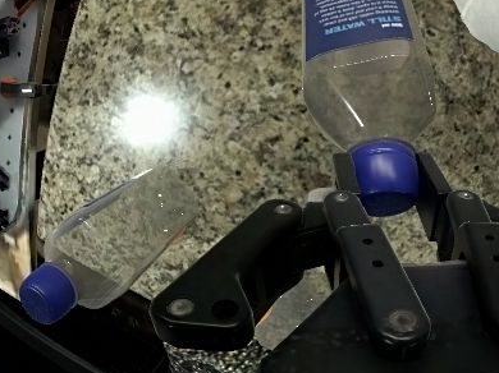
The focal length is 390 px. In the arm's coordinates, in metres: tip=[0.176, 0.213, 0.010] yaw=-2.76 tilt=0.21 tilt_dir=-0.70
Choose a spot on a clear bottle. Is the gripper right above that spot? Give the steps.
Clear bottle: pixel (101, 226)
Going straight down, the gripper lands at: (377, 165)
Offset right in the picture ≈ -0.161 m
Offset up in the picture ≈ -0.042 m
Picture right, in the arm's axes = (cos(yaw), sin(yaw)) = (cos(-2.76), sin(-2.76)) = (-0.928, -0.372)
Picture up, in the arm's axes = (-sin(yaw), cos(yaw)) = (0.372, -0.928)
Move = offset right × picture right + offset up × picture up = -0.161 × (-0.928, -0.372) + (-0.042) × (0.372, -0.928) = (0.134, 0.099) m
New position = tip + move = (0.176, 0.213) + (0.134, 0.099) = (0.310, 0.312) m
Length of the move = √(0.134² + 0.099²) = 0.167 m
Lined up (within 0.02 m)? 0.167 ≥ 0.02, so no
